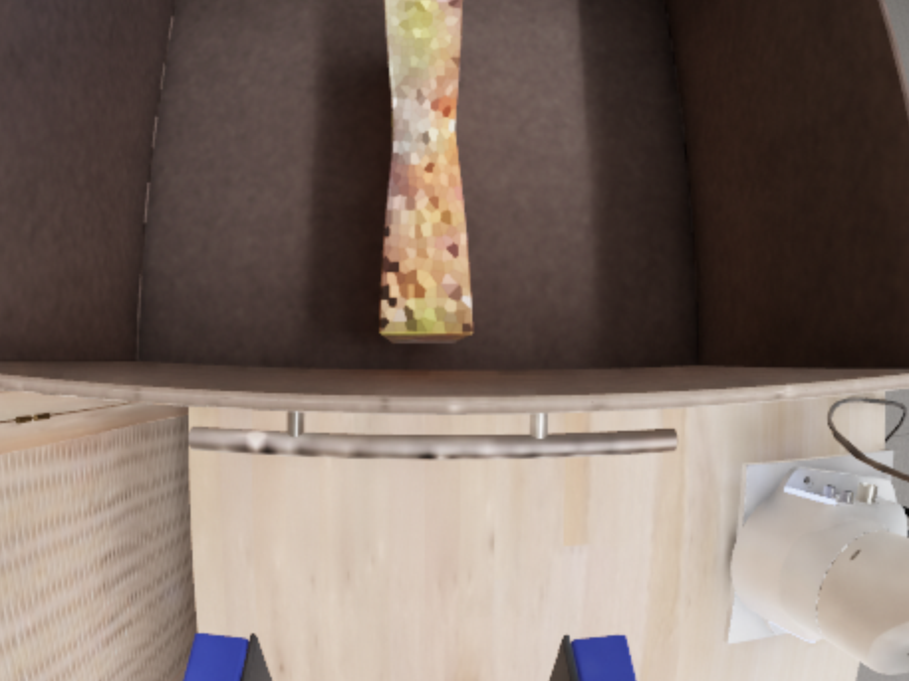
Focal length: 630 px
Break down the path from the hand to the spot at (260, 40) into its three gripper-frame parts.
Left by 9.8 centimetres / up by 8.7 centimetres / forward by 33.6 centimetres
left/right distance from the fingertips to the spot at (215, 108)
Left by 12.3 centimetres
From the hand camera, give the spot at (215, 108)'s vertical offset from the gripper centerline.
Up by 4.9 centimetres
The spot at (215, 108): how far in front of the fingers, along the direction the hand points?
About 31.2 centimetres
